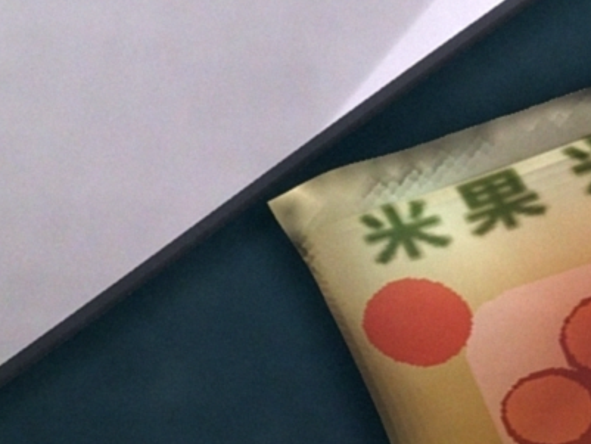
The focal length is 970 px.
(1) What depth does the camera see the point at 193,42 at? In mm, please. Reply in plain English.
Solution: From the lens, the point at 193,42 is about 176 mm away.
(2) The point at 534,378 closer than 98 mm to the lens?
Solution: No
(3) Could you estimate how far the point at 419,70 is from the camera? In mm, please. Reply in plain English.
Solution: The depth at the point at 419,70 is 177 mm.
